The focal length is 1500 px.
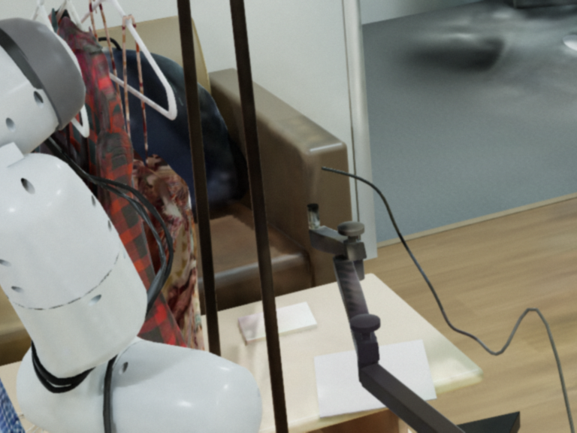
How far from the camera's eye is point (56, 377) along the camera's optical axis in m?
1.352

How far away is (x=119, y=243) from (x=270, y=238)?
213.2cm

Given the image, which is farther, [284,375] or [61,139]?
[284,375]

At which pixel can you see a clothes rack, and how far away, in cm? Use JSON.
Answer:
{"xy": [256, 192], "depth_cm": 206.6}

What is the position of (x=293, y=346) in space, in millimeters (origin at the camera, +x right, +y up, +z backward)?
(10, -255, -2939)

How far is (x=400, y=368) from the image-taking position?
2.816m

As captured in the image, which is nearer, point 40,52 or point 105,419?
point 40,52

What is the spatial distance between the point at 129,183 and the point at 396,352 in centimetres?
113.5

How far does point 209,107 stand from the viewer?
3573 mm

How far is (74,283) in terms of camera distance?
49.56 inches

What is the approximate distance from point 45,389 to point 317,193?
193.2 centimetres

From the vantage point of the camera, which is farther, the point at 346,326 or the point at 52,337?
the point at 346,326

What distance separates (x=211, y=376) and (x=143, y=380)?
64 millimetres

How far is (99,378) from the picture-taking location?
1396mm

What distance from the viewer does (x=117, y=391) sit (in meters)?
1.386

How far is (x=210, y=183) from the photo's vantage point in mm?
3536

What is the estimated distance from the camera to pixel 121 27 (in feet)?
12.226

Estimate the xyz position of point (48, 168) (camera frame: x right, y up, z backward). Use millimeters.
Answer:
(-199, 40, -1241)

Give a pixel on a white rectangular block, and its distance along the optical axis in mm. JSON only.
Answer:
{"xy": [288, 316], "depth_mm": 3040}
